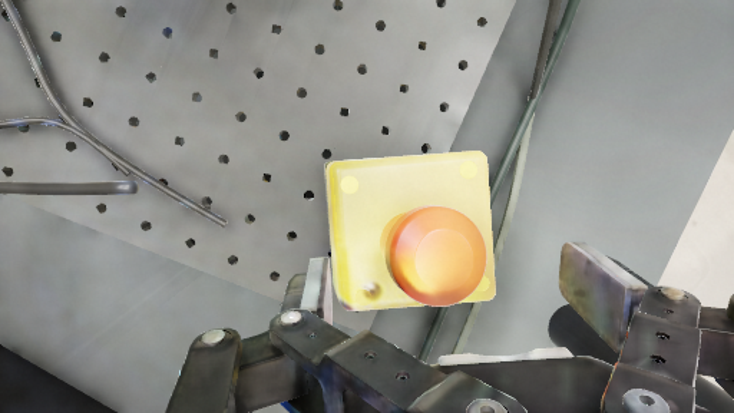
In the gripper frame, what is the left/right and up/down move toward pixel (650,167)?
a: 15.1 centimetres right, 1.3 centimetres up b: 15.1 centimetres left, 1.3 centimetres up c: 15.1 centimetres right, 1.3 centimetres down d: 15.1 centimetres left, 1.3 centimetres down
a
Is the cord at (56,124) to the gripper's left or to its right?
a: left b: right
a
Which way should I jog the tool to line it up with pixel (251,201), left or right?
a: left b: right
a
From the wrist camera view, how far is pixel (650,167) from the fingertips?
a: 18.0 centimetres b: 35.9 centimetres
a
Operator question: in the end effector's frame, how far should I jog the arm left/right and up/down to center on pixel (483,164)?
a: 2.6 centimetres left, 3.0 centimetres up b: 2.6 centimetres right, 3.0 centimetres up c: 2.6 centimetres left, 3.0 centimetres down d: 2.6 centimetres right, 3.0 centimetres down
b
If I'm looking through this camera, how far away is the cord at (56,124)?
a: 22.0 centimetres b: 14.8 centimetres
a
